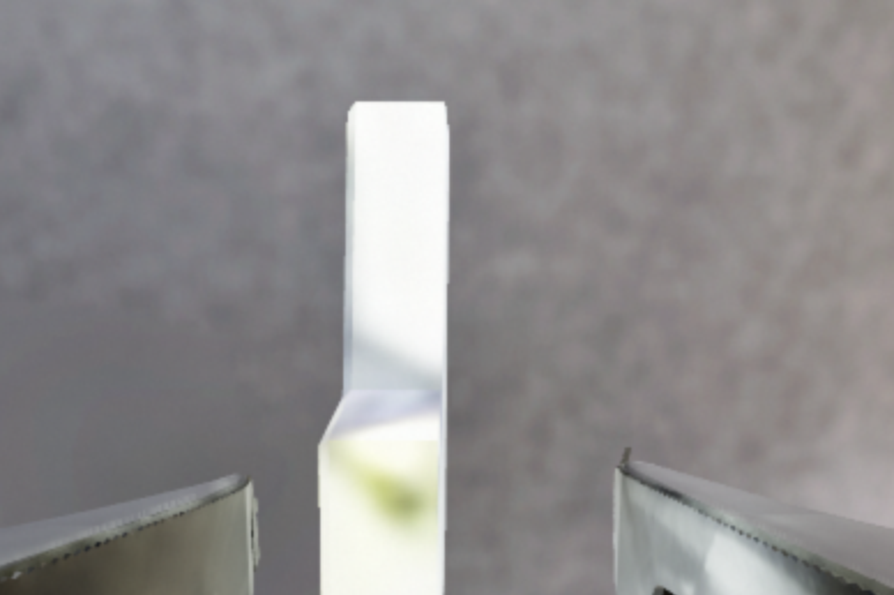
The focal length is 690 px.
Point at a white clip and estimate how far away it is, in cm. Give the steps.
Location: (385, 199)
Endpoints: (343, 374), (446, 375)
Span in pixels = √((446 − 343)² + (375 − 374)²) = 103 px
Physical span ≈ 1.2 cm
Depth = focal length × physical span ÷ span in pixels = 690 × 1.2 ÷ 103 = 8.0 cm
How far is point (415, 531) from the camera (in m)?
0.07
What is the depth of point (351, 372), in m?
0.08
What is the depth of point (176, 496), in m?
0.07
